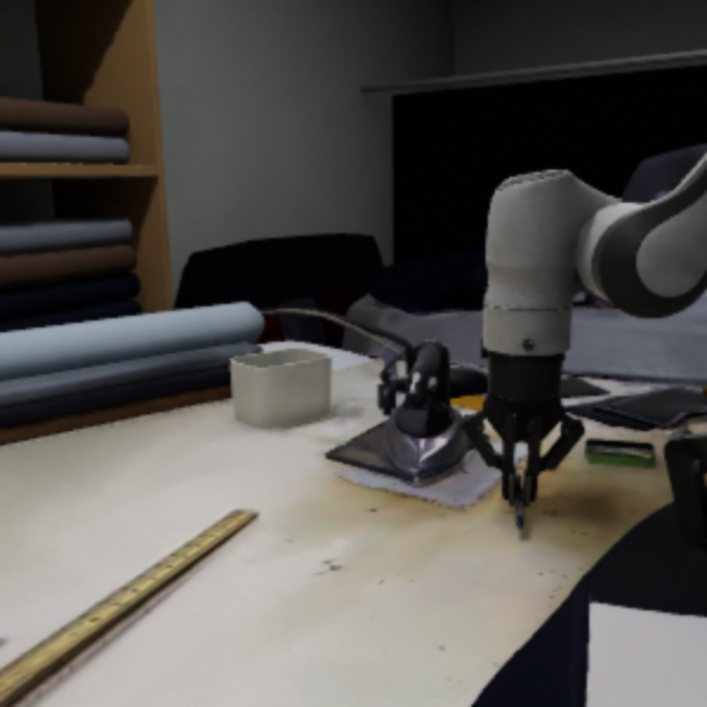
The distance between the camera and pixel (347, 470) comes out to 1.03 m.
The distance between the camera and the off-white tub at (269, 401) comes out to 1.20 m.
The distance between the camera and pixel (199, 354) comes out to 1.36 m.
